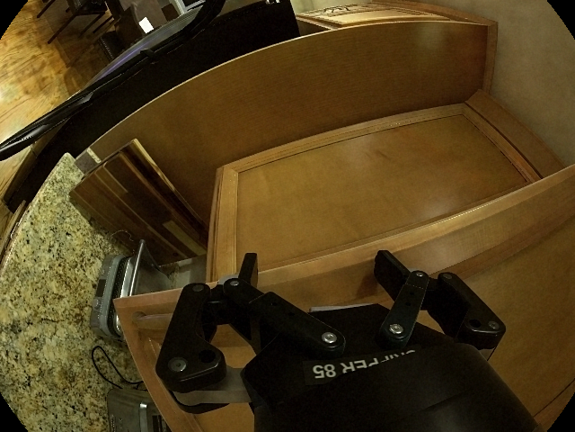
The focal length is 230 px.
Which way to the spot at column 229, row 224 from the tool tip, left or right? left
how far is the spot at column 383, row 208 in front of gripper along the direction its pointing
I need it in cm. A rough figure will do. about 28 centimetres
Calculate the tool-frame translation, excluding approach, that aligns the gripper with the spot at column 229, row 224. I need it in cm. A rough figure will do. left 14 centimetres; down 9 centimetres
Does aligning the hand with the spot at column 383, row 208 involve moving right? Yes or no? yes
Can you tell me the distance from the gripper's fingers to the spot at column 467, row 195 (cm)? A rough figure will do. about 45 centimetres
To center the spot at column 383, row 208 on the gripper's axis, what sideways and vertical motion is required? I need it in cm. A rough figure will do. right 19 centimetres; down 3 centimetres
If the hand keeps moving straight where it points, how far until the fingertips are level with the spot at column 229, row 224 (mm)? about 369 millimetres
